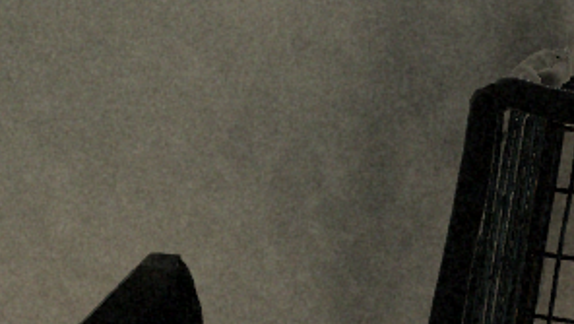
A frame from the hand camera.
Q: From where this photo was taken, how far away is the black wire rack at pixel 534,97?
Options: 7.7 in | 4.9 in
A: 4.9 in
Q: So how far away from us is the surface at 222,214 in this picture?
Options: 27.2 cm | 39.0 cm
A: 27.2 cm
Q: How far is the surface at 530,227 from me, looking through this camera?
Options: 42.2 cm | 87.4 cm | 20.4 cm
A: 20.4 cm
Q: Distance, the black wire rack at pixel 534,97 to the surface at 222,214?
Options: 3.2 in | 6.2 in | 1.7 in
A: 6.2 in
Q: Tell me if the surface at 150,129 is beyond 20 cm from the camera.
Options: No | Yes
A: Yes
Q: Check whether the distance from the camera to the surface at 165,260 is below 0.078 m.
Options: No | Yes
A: No
